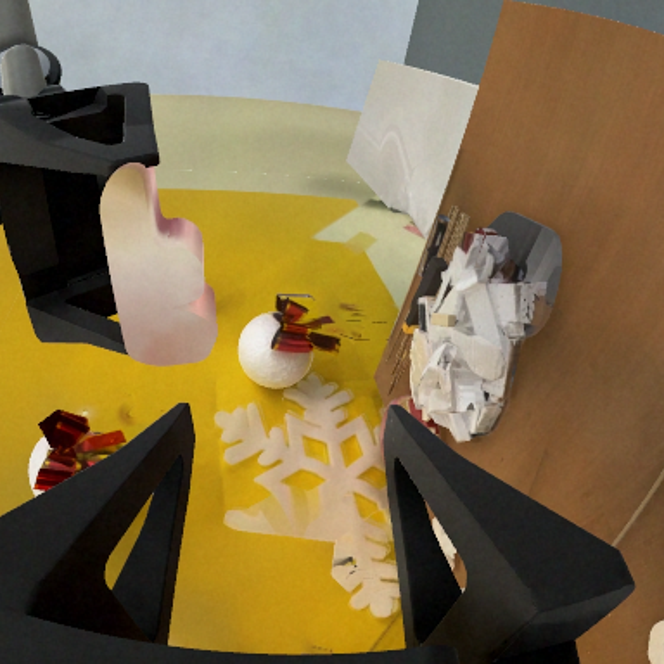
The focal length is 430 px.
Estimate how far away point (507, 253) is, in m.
0.303
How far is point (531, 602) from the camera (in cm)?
4.0
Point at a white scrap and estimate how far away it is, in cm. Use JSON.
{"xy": [453, 300], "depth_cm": 34.7}
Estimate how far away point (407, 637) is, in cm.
8.5
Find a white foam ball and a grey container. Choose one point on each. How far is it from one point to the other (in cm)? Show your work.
White foam ball: at (270, 346), depth: about 51.7 cm
Grey container: at (529, 255), depth: about 28.4 cm
Difference across the image: about 21.5 cm
Depth difference = 51.7 - 28.4 = 23.3 cm
Total distance = sqrt(difference across the image^2 + depth difference^2) = sqrt(21.5^2 + 23.3^2) = 31.7 cm
